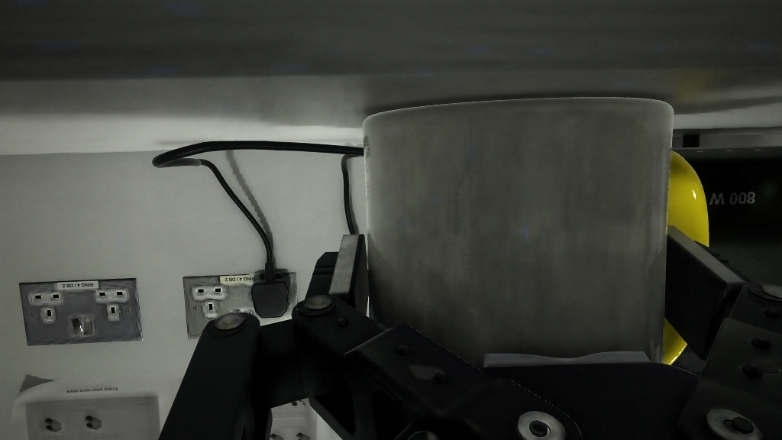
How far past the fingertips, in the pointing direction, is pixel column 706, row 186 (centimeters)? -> around 17.6 centimeters
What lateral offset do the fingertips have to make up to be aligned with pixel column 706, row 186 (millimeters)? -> 180 millimeters to the right
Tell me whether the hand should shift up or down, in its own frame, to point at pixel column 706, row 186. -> down
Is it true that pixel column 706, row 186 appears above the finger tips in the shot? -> yes
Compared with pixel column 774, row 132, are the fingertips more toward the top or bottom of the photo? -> bottom
